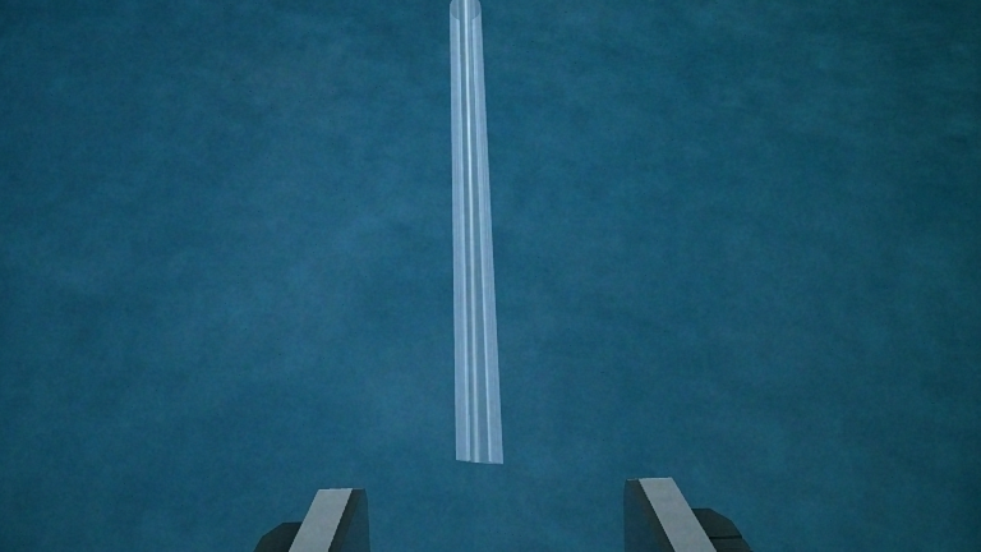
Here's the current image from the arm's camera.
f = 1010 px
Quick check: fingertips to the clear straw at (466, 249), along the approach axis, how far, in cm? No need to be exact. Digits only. 13
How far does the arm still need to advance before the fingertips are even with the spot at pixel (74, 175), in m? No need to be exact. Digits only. 0.17
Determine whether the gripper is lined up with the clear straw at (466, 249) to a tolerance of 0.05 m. Yes
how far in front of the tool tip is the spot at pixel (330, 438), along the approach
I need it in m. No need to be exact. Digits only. 0.09
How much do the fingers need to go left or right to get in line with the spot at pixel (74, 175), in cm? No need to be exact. left by 12
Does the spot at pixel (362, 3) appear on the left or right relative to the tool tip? left
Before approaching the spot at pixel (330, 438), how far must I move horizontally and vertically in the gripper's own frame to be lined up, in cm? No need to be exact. left by 4, down by 1
